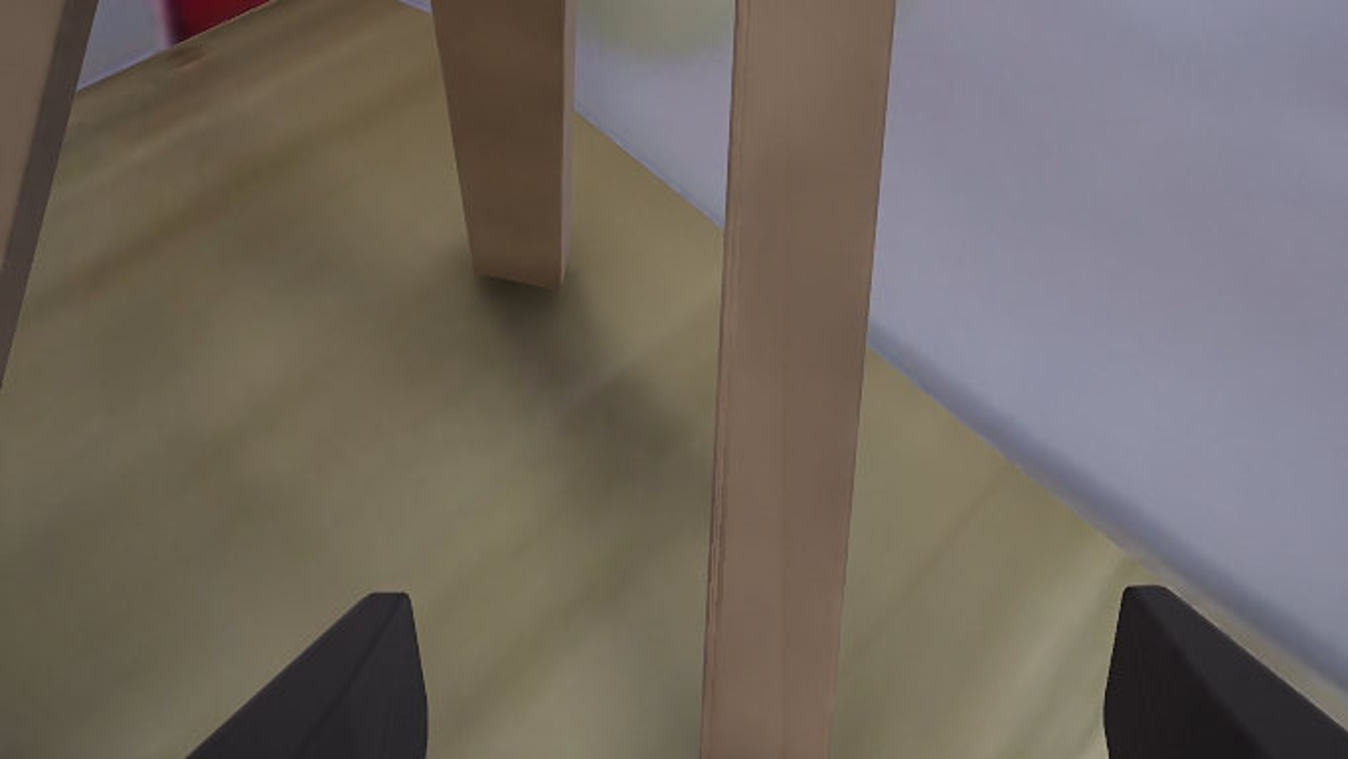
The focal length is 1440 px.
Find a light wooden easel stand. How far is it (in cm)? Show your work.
Position in the image: (809, 418)
Opposite edges: (721, 280), (871, 287)
Apparent size = sqrt((871 - 721)^2 + (287 - 280)^2) = 150 px
True size: about 1.8 cm
Depth = focal length * true size / apparent size = 1440 * 1.8 / 150 = 17.3 cm
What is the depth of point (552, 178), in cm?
28.7
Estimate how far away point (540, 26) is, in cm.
22.9
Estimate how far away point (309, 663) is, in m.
0.091
